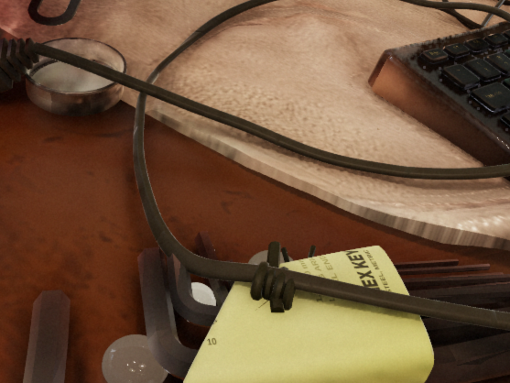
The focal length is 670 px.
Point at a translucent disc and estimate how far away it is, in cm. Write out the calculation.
Position in the image: (122, 371)
Opposite edges: (107, 381), (152, 354)
Size in pixels = sqrt((152 - 107)**2 + (381 - 354)**2) = 52 px
Actual size ~ 1.4 cm
Depth = focal length * actual size / size in pixels = 670 * 1.4 / 52 = 18.0 cm
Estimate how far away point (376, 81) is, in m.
0.347
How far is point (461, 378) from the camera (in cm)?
20.8
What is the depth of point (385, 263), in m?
0.221
